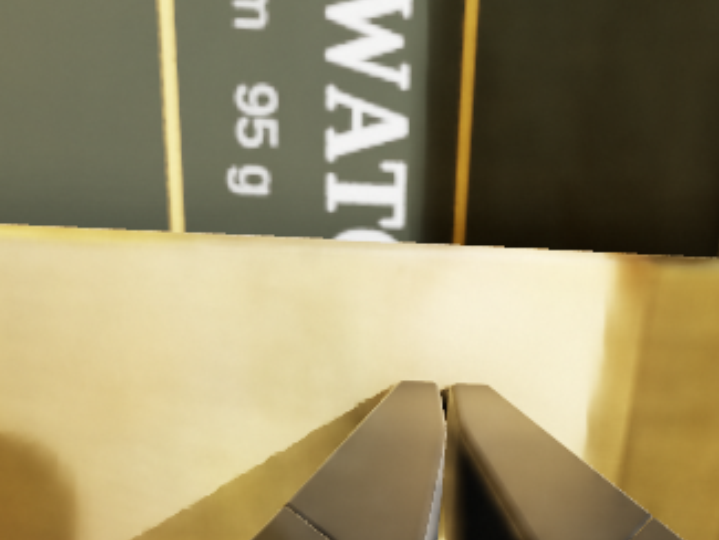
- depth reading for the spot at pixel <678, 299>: 103 millimetres
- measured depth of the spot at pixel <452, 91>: 125 millimetres
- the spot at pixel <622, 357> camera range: 106 millimetres
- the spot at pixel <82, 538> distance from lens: 119 millimetres
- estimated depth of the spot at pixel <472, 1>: 121 millimetres
